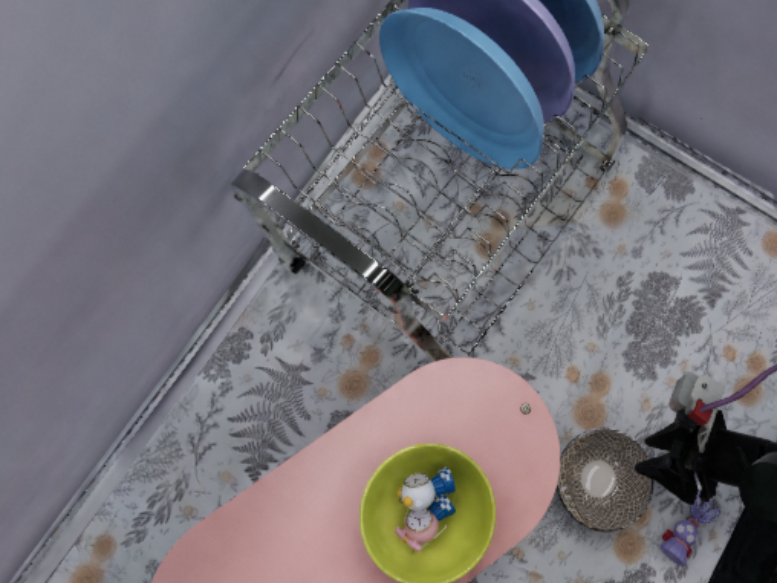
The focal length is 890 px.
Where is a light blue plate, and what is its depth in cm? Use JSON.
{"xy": [448, 68], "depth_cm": 89.1}
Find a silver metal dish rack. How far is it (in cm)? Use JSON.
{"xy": [280, 204], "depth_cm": 81.4}
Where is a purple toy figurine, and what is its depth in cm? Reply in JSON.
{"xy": [675, 542], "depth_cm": 112.9}
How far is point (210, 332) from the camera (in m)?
1.21
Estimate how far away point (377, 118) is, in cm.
131.2
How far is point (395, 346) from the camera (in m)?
1.20
